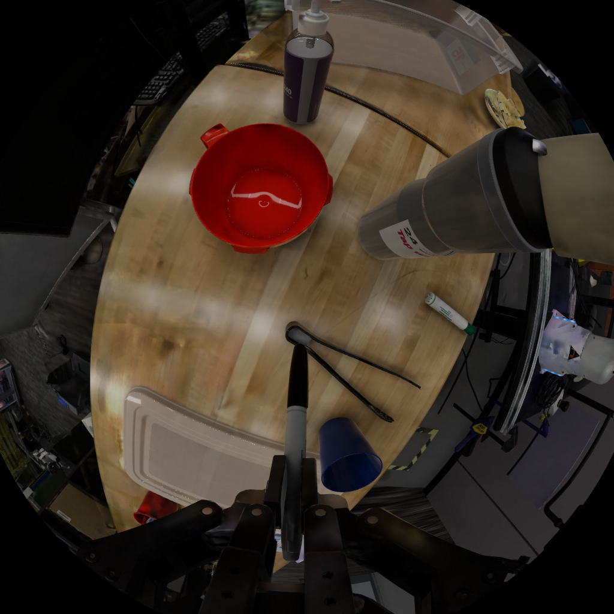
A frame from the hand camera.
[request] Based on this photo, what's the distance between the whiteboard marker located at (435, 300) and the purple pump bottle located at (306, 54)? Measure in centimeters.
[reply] Estimated: 33.7 cm.
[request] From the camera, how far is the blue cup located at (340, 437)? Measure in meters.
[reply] Approximately 0.275 m.
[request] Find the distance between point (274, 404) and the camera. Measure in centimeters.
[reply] 31.8 cm.
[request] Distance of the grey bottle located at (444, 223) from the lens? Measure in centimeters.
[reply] Approximately 12.3 cm.
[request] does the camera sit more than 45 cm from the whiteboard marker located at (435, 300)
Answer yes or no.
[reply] No
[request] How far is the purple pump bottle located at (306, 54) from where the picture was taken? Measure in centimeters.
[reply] It's 12.6 cm away.
